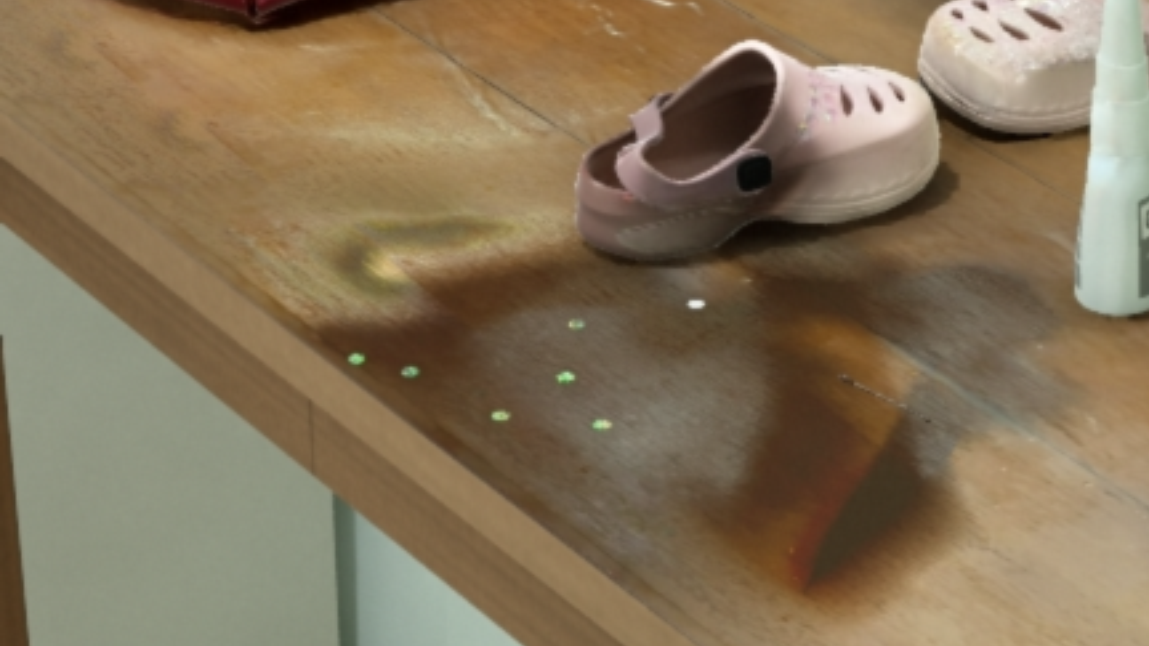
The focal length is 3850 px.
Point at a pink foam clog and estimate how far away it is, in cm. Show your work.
Position in the image: (743, 144)
Edge pixels: (577, 178), (930, 102)
Apparent size = √((930 − 577)² + (178 − 102)²) = 361 px
True size ≈ 14.8 cm
Depth = focal length × true size ÷ apparent size = 3850 × 14.8 ÷ 361 = 157.8 cm
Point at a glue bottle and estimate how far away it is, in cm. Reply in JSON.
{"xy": [1126, 182], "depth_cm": 142.7}
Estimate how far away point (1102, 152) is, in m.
1.43
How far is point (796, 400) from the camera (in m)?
1.39
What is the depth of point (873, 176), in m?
1.51
